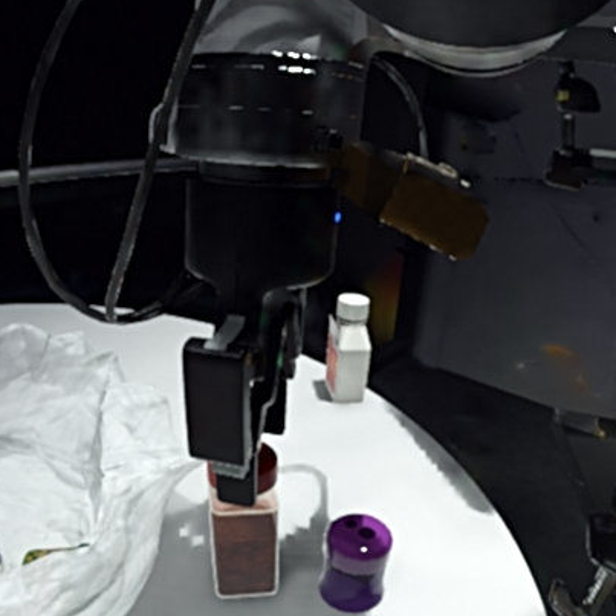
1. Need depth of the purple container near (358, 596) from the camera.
Its depth is about 32.4 cm.
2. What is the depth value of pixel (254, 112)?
Its depth is about 21.0 cm.
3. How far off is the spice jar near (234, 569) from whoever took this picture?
Somewhere near 32.5 cm.
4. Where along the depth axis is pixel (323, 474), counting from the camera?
Close to 47.8 cm.
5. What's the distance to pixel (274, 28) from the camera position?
Estimated at 20.0 cm.
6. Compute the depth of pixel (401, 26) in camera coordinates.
13.3 cm or so.
